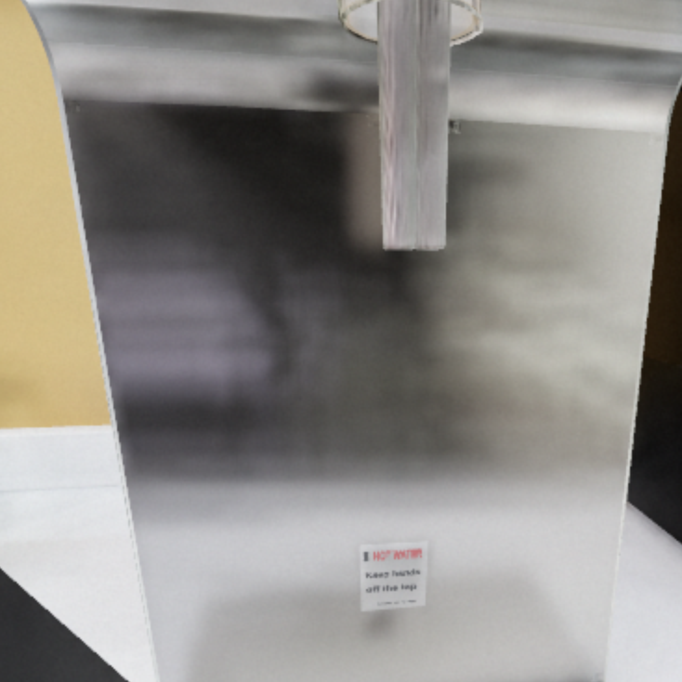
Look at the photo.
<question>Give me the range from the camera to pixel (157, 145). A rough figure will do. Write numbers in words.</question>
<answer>eight inches</answer>
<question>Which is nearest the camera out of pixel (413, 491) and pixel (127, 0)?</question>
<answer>pixel (127, 0)</answer>
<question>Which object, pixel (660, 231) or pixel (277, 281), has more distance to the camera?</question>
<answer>pixel (660, 231)</answer>
